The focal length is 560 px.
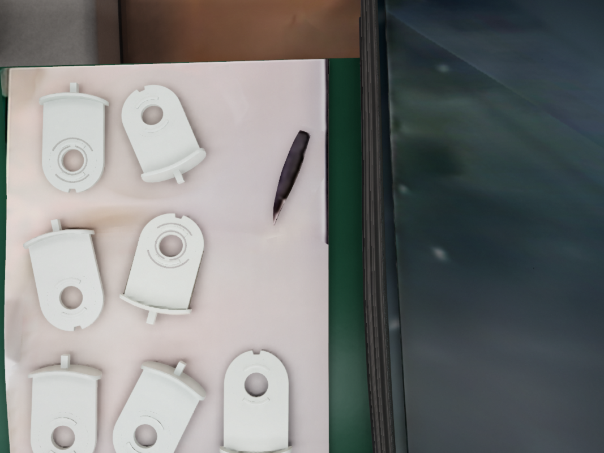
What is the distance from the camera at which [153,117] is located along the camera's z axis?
504 mm

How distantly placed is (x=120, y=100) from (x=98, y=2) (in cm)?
65.2

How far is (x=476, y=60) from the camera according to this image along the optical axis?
13.96 inches

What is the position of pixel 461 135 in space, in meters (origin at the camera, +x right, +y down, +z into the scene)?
(0.098, -0.056, 0.349)

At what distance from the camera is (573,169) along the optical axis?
0.348m

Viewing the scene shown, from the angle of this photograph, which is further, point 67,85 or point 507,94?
point 67,85

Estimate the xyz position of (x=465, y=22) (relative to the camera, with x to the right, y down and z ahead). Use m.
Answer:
(0.102, -0.128, 0.357)

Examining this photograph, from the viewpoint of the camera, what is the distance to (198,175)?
0.499 metres

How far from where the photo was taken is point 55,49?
38.72 inches

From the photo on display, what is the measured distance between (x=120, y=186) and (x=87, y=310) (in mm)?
111

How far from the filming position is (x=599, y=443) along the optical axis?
33.0cm

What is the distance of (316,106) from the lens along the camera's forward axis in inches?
20.02

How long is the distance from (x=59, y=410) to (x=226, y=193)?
0.229 metres

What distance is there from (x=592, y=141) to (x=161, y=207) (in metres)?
0.336

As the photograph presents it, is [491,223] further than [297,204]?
No

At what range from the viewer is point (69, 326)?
0.476m

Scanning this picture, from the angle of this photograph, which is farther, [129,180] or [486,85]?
[129,180]
